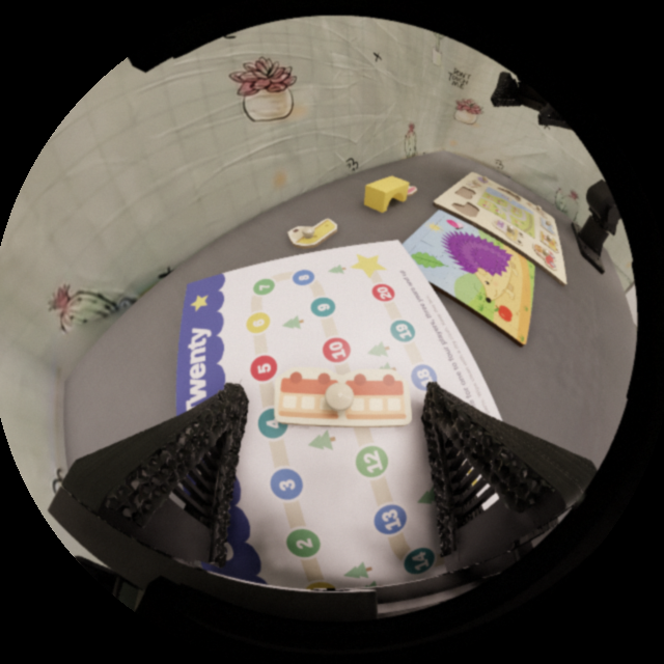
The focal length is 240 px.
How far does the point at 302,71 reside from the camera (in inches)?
5.74

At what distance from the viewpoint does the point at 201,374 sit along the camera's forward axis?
111 millimetres

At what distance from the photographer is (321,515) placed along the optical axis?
77 mm

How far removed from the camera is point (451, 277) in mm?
187

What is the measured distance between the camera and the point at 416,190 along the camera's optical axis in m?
0.29

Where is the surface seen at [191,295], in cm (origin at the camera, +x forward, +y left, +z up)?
(14.1, 9.7, 2.5)

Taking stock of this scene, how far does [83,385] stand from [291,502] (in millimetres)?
232

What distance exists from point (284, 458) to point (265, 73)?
12.58 inches

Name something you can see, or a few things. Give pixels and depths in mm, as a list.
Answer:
- hedgehog puzzle board (496,321): 162 mm
- yellow arch block (382,192): 231 mm

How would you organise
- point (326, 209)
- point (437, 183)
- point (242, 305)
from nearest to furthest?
point (242, 305)
point (326, 209)
point (437, 183)

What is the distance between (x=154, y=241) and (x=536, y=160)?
2.663 feet

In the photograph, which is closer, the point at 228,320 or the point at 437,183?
the point at 228,320

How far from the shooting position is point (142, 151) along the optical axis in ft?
0.36

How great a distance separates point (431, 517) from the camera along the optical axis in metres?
0.07

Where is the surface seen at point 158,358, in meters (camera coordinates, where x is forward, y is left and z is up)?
(0.152, 0.139, -0.021)

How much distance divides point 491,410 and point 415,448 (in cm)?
4.7

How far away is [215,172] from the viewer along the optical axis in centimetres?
17.8

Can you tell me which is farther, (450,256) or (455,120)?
(455,120)
